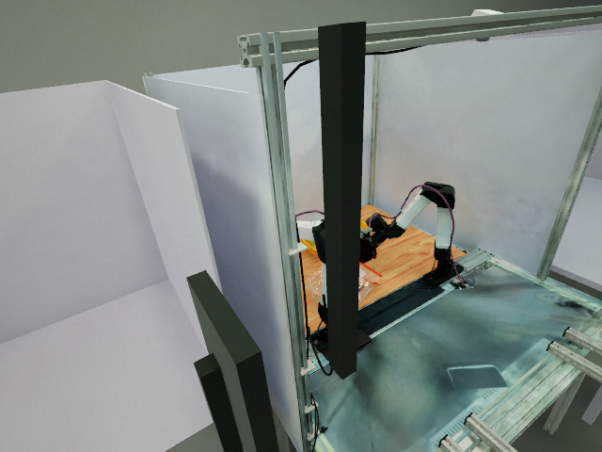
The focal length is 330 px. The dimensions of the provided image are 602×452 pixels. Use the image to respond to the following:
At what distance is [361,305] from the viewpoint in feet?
4.562

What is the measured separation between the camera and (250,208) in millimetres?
655

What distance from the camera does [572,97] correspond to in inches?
47.34

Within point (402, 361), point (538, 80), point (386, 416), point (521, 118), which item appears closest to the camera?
point (386, 416)

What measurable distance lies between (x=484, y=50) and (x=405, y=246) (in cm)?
92.1

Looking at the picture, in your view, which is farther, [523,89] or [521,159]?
[521,159]

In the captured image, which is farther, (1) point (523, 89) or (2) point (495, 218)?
(2) point (495, 218)

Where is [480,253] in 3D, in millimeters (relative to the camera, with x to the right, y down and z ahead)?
(870, 135, 1664)

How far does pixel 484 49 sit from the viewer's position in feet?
4.545

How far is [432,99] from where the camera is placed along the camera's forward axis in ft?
5.426

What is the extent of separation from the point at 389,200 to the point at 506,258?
0.733 meters

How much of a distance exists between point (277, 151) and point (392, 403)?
881mm

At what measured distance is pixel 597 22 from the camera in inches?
35.16

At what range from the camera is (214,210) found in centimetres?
92.8

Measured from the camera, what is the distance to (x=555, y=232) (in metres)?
1.367

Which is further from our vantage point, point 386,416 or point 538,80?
point 538,80

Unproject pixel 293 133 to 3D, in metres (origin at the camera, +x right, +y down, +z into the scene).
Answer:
(-0.047, -0.488, 1.734)

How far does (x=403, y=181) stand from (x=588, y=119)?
0.883m

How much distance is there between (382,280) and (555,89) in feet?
3.140

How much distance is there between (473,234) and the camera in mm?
1700

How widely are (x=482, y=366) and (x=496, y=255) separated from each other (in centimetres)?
69.9

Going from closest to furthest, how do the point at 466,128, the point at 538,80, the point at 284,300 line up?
the point at 284,300 < the point at 538,80 < the point at 466,128

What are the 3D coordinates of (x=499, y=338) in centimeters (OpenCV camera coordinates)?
(70.1, 39.9, 121.2)
